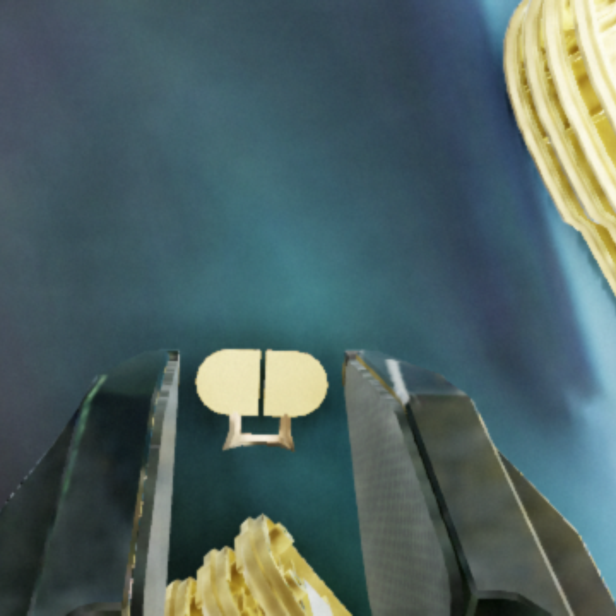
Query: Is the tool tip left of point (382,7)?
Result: Yes
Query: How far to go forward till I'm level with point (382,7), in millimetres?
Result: 34 millimetres
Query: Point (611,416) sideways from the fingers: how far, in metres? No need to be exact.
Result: Right: 0.06 metres
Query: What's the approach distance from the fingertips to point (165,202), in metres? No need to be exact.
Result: 0.02 metres
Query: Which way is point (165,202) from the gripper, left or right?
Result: Left
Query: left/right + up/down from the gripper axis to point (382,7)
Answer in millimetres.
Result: Right: 20 millimetres, then up: 45 millimetres
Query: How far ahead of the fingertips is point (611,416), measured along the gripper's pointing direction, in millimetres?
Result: 7 millimetres
